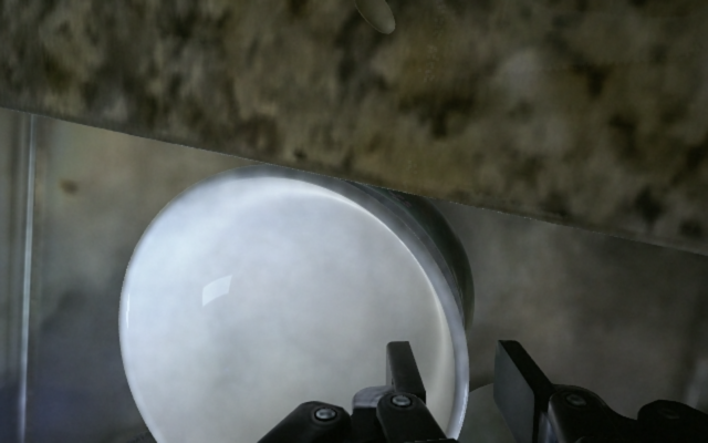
(1) Find the left/right offset of the surface at <47, 430> relative to the tips of the gripper. Reply in plain English.
Solution: Roughly 25.9 centimetres to the left for the surface at <47, 430>.
(2) Compute the displacement from the fingertips to the surface at <25, 384> in the end-effector frame. Reply in plain English.
Solution: It's 27.1 centimetres to the left, 10.4 centimetres down and 18.9 centimetres forward.
(3) The surface at <27, 395>: offset from the fingertips, in the hand frame? Reply in plain English.
Solution: It's 27.2 centimetres to the left, 11.3 centimetres down and 19.0 centimetres forward.
